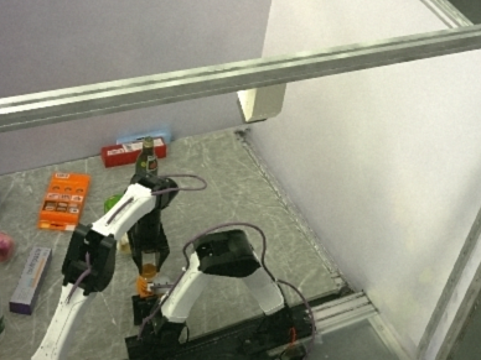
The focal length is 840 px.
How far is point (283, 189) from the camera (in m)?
2.62
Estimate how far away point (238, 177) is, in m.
2.56
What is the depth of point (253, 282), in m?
1.92
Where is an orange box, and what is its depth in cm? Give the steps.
Pixel: (61, 207)
Opposite edges: (45, 196), (84, 207)
Size in pixels = sqrt((84 - 45)**2 + (207 - 196)**2) = 41 px
Physical size ~ 11.1 cm
Depth = focal length * physical size / size in pixels = 840 * 11.1 / 41 = 227.4 cm
